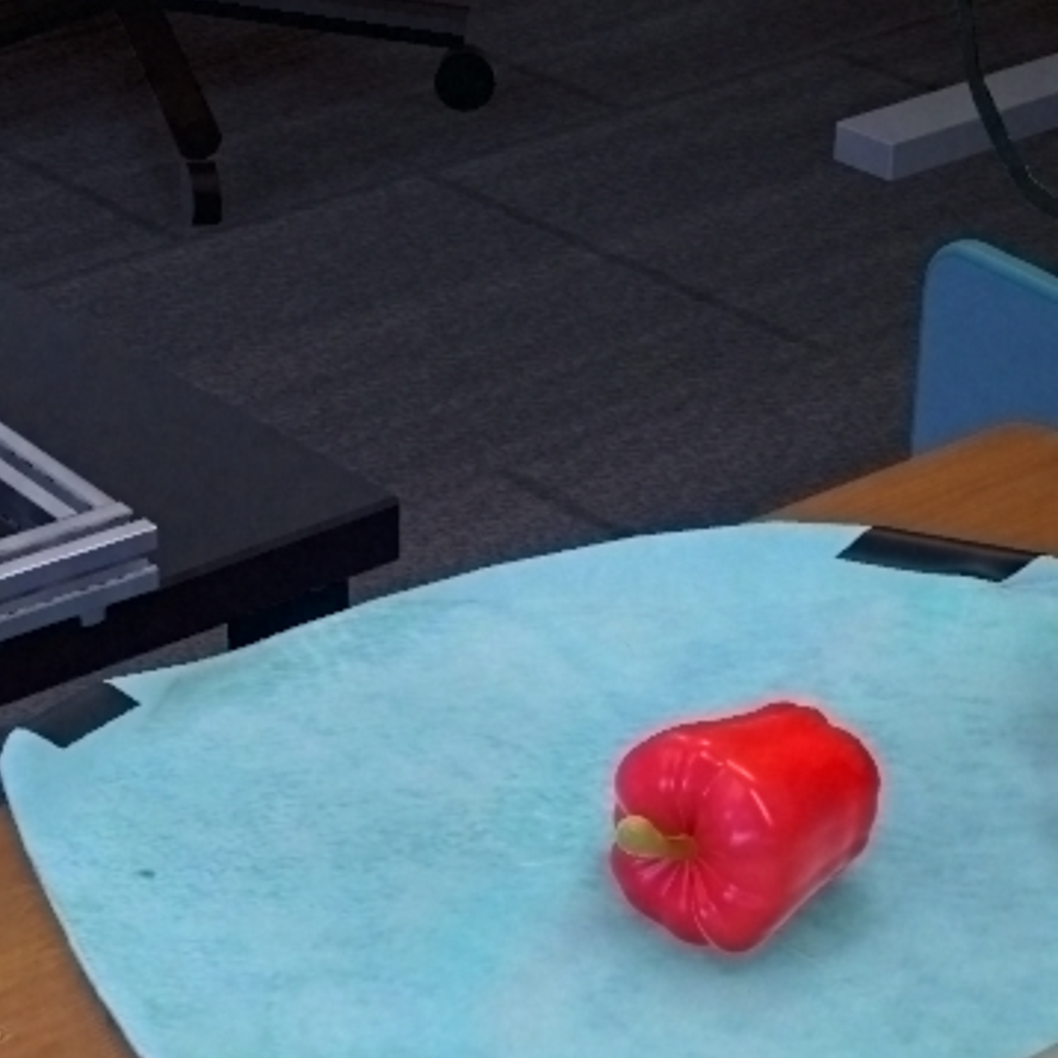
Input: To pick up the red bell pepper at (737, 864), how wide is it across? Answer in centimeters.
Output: 6.1 cm.
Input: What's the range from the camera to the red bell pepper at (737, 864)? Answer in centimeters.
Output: 76.8 cm.
